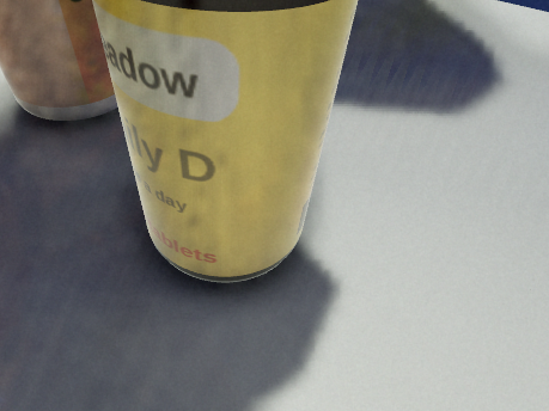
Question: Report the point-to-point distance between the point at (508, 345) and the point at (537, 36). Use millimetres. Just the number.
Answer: 222

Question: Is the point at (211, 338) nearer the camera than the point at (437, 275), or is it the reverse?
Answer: point at (211, 338)

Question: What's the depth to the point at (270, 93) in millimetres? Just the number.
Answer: 61

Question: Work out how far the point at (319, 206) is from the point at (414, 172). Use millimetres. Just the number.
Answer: 42

